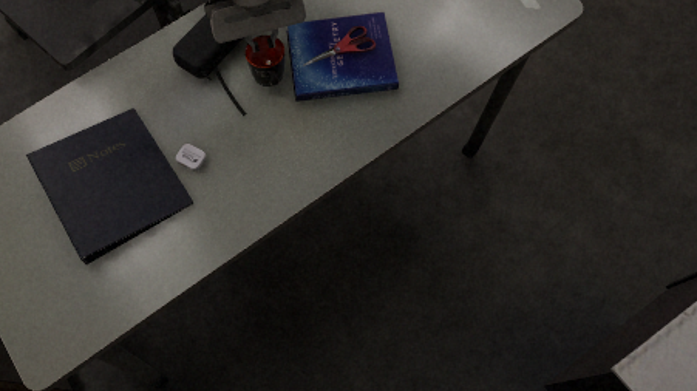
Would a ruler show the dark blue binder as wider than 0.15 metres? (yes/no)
Yes.
